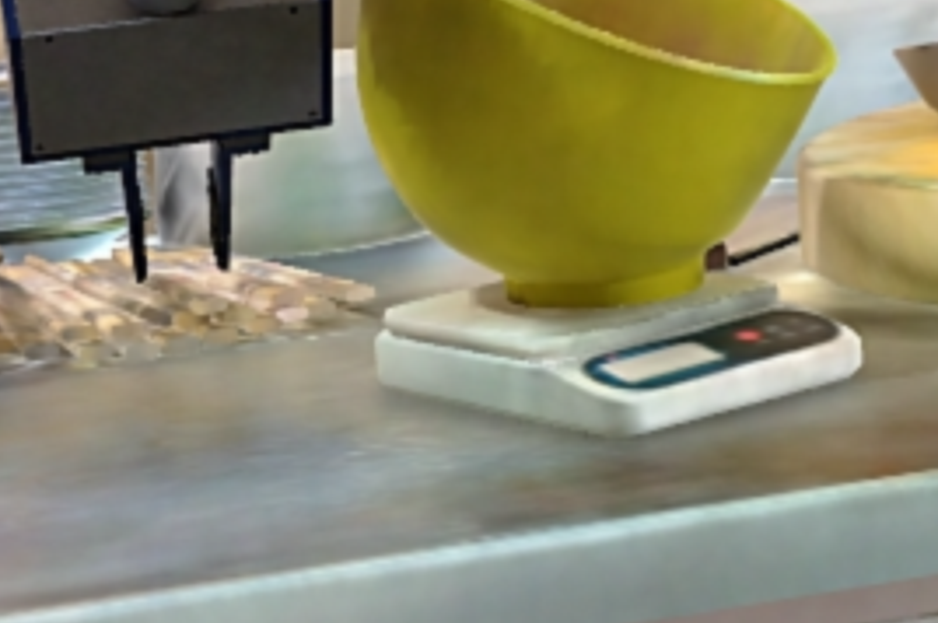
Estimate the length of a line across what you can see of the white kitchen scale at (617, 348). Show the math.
Physical size ≈ 21.5 cm
Edges: (378, 364), (860, 348)
Size in pixels = √((860 − 378)² + (364 − 348)²) = 482 px
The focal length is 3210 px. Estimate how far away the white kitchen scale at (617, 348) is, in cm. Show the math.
Distance = focal length × physical size ÷ size in pixels = 3210 × 21.5 ÷ 482 = 143.2 cm
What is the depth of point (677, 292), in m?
1.407
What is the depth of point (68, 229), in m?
1.828
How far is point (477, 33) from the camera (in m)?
1.320
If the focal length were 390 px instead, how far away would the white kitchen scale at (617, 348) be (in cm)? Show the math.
Distance = focal length × physical size ÷ size in pixels = 390 × 21.5 ÷ 482 = 17.4 cm
